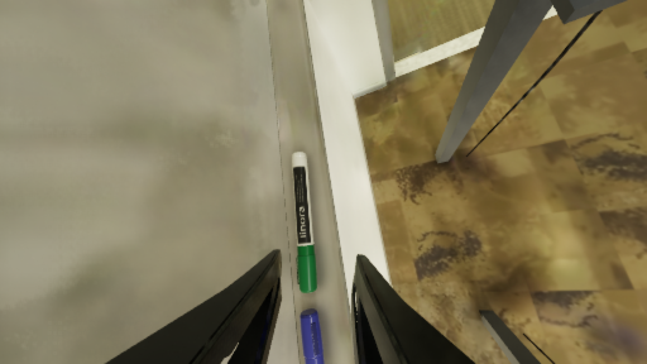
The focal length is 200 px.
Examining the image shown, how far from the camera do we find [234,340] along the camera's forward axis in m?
0.049

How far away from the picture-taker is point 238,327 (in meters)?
0.050

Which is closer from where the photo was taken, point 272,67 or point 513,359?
point 272,67

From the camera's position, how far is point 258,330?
0.074 m

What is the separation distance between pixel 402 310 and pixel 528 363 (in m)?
0.725

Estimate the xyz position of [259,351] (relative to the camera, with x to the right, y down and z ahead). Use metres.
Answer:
(-0.023, 0.062, 0.072)

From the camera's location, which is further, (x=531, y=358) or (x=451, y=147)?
(x=451, y=147)

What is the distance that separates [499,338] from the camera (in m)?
0.568

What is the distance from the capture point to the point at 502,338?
0.562 meters

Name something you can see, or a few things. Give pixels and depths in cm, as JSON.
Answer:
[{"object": "marker", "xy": [303, 185], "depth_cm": 19.5}]

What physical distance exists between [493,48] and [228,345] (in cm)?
42.4

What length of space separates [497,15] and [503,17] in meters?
0.015

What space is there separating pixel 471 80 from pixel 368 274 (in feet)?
1.495

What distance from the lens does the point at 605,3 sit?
143 mm

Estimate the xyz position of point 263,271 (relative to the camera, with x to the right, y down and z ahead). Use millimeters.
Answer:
(-22, 32, 71)

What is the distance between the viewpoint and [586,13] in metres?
0.149

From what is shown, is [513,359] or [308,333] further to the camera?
[513,359]

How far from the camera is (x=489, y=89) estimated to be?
374 mm
